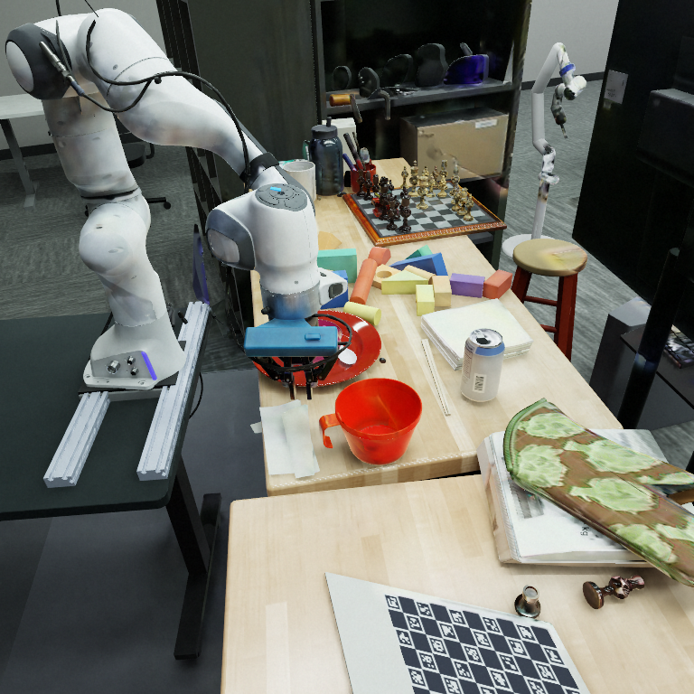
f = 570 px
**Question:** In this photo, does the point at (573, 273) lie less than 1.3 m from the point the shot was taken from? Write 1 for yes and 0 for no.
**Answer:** 0

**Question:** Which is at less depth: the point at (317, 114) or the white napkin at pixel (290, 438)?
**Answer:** The white napkin at pixel (290, 438).

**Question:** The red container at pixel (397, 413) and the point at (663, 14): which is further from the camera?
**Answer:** The point at (663, 14).

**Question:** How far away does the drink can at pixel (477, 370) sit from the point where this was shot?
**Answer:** 1.0 m.

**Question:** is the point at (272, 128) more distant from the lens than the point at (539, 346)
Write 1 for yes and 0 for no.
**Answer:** 1

